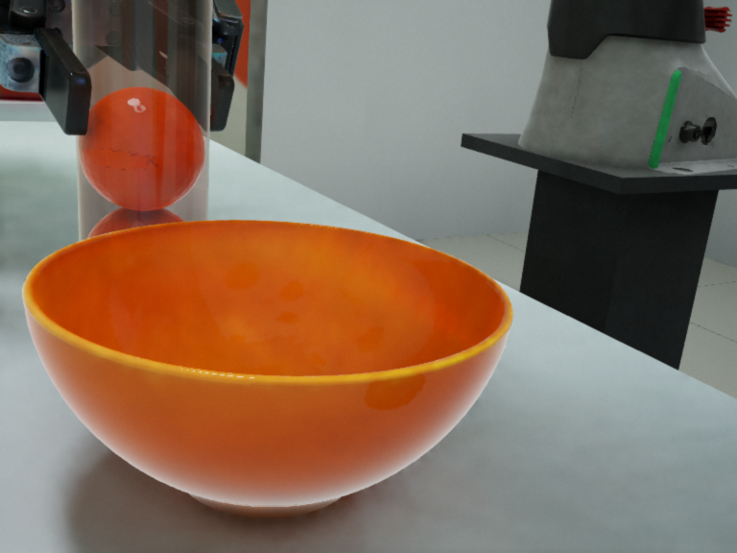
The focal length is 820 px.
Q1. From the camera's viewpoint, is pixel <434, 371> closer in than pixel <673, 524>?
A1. Yes

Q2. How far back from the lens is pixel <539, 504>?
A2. 21.0 centimeters

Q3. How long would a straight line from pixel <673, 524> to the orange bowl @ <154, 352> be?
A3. 14.5 centimeters

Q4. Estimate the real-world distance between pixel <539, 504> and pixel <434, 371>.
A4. 7.3 centimeters

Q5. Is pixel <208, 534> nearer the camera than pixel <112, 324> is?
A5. Yes

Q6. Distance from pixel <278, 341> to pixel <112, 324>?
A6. 5.0 centimeters

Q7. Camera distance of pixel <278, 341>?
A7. 24.8 centimeters

